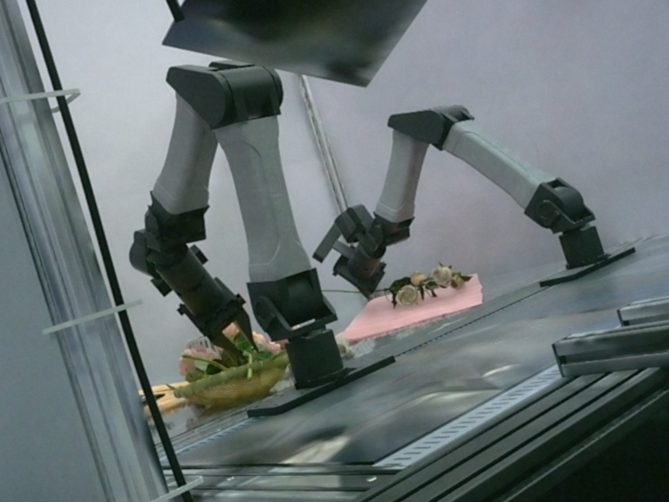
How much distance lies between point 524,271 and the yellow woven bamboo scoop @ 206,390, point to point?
89.6 centimetres
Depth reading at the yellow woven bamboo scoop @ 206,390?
120.0 centimetres
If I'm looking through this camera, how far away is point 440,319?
147.3 centimetres
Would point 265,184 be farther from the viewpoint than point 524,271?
no
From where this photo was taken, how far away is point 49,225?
71.2 centimetres
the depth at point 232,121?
105.7 centimetres
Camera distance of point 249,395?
121.1 centimetres
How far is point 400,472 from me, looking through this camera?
63.2 centimetres
